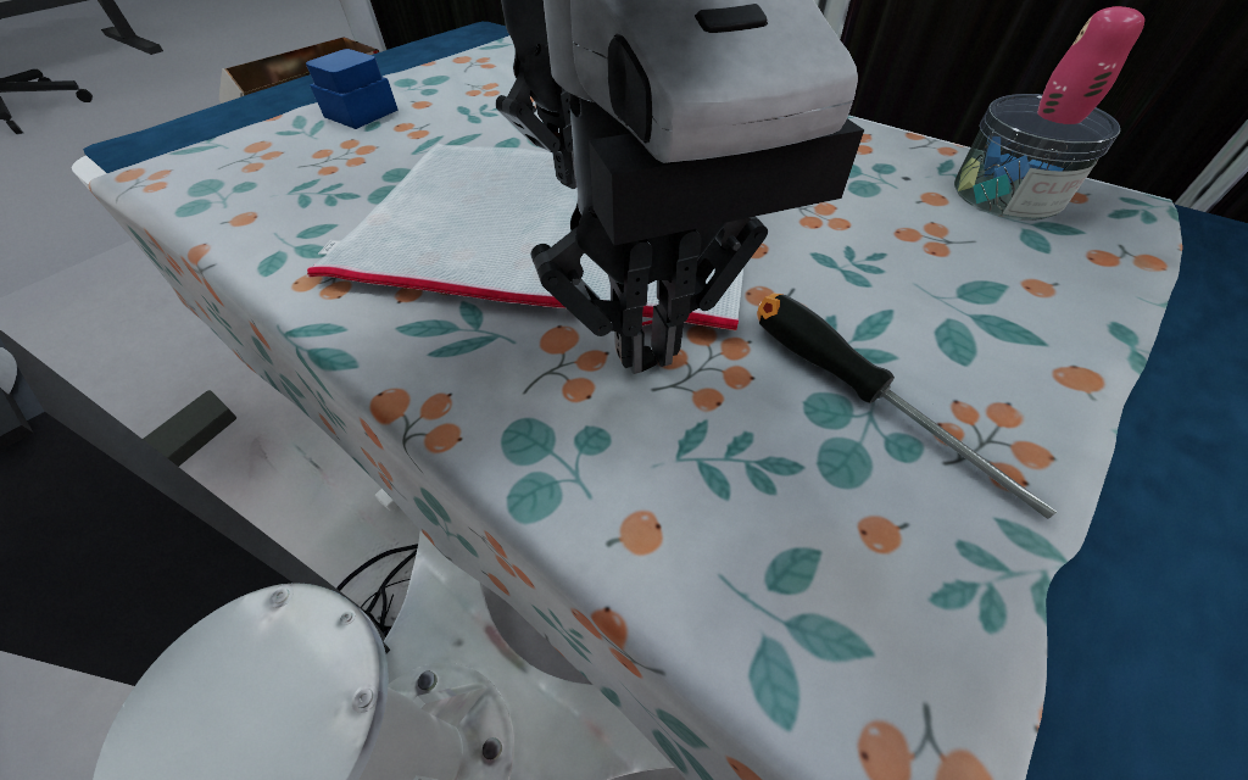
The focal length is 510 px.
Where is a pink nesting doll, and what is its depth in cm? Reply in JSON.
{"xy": [1112, 33], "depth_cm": 37.1}
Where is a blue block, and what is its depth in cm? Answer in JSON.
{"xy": [351, 87], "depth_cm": 57.5}
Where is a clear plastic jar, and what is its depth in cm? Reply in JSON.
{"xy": [1031, 190], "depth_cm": 43.1}
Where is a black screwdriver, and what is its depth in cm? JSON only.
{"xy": [786, 328], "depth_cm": 33.8}
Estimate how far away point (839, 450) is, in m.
0.303
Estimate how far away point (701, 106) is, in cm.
14.0
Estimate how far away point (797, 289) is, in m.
0.398
